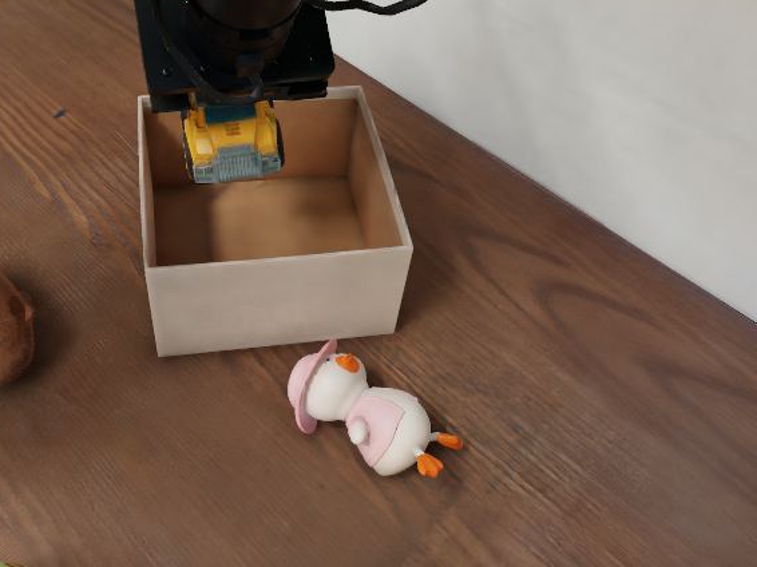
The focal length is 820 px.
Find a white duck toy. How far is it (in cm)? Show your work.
Location: (399, 445)
Endpoints: (293, 367), (438, 470)
Span in the image = sqrt((438 - 293)**2 + (470 - 367)**2) = 178 px
Actual span ~ 12.1 cm
Distance = focal length * actual span / span in the image = 820 * 12.1 / 178 = 55.7 cm
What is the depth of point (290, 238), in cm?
69.7
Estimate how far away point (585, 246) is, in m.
0.722
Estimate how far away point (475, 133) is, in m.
0.797
